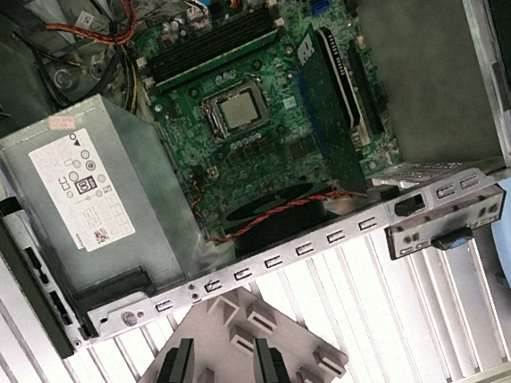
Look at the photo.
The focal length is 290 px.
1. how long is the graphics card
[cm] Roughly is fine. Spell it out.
sixteen centimetres
